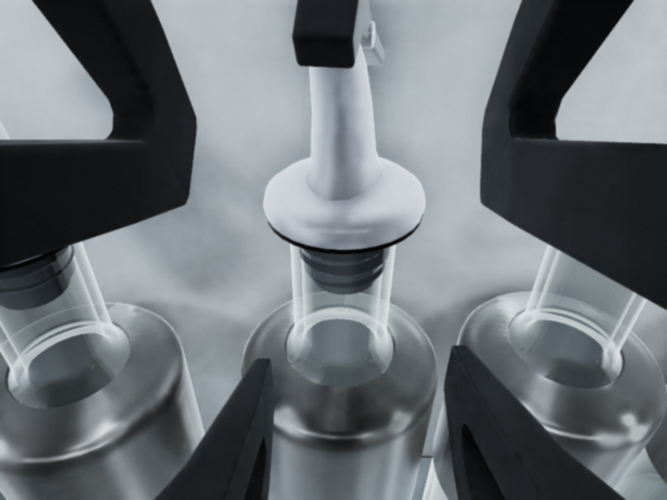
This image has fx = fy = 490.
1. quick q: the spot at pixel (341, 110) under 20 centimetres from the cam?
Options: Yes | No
Yes
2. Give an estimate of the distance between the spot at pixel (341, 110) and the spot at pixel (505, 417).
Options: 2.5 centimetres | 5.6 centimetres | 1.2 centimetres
5.6 centimetres
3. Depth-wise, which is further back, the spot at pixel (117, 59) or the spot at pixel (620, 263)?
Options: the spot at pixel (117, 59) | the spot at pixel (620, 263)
the spot at pixel (117, 59)
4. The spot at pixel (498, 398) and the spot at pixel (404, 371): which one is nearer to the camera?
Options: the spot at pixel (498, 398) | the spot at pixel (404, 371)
the spot at pixel (498, 398)
